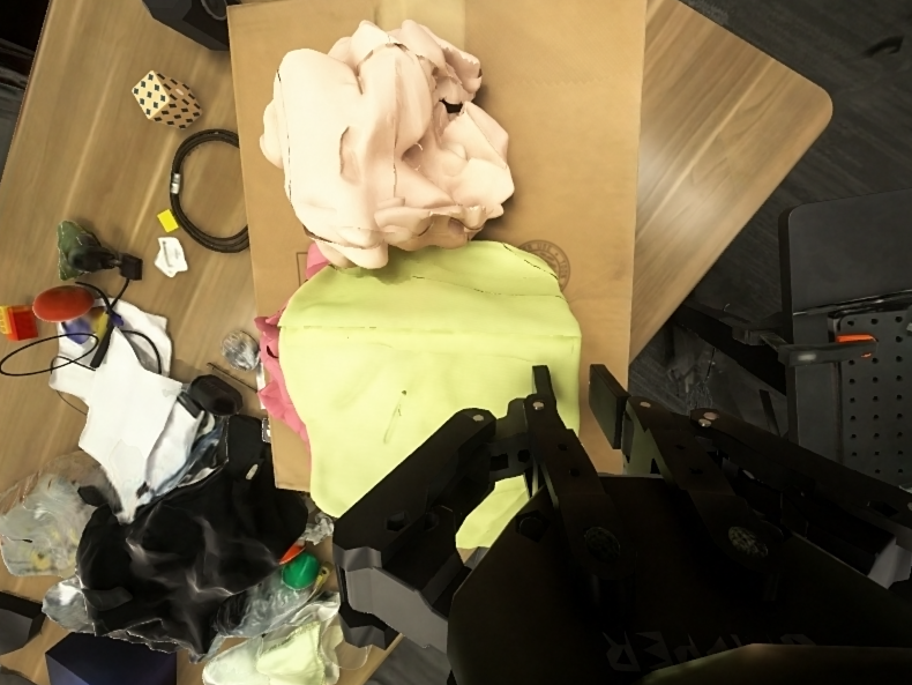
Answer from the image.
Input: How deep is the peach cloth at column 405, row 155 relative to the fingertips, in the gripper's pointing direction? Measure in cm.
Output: 9.2 centimeters
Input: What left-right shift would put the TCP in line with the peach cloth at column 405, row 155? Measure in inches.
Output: Left: 3.9 inches
